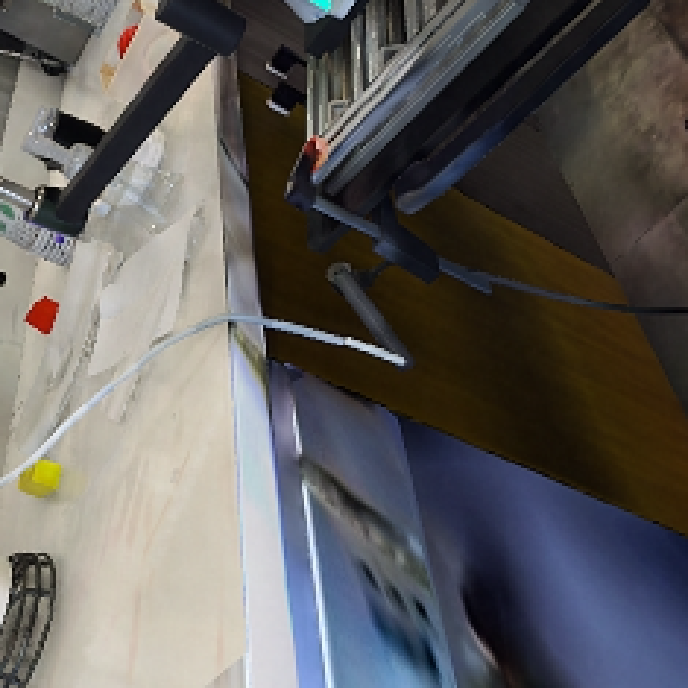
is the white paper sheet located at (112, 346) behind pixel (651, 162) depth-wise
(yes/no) No.
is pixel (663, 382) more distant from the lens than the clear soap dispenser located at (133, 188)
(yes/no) Yes.
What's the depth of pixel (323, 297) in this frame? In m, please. 1.028
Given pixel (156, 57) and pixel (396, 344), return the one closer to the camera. pixel (396, 344)
